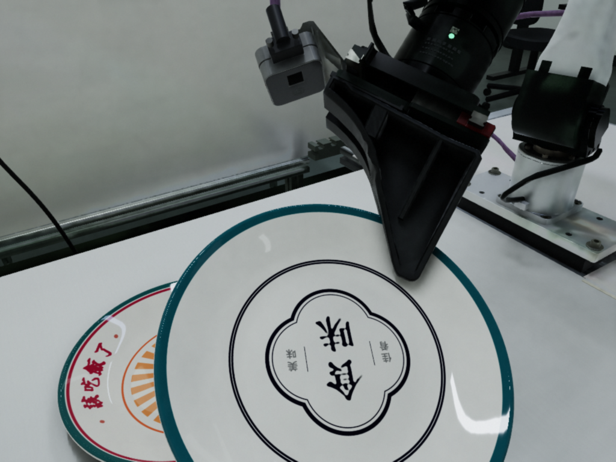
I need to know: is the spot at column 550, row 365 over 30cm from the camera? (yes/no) Yes.
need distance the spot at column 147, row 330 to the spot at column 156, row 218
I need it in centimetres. ~178.7cm.
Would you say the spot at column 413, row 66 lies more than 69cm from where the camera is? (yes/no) No.
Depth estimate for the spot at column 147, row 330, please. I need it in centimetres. ~44.4cm.
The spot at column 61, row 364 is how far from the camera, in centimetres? ~42.0cm.
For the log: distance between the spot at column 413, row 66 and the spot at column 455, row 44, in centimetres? ~2.9cm.
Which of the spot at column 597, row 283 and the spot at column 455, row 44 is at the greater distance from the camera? The spot at column 597, row 283.
